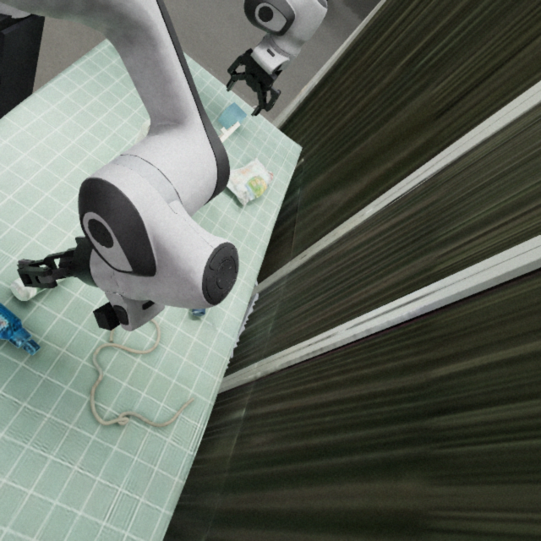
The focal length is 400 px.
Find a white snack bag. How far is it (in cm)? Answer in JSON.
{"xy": [255, 178], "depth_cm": 107.6}
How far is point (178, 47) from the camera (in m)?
0.38
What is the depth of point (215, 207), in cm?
101.0
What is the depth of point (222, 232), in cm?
98.8
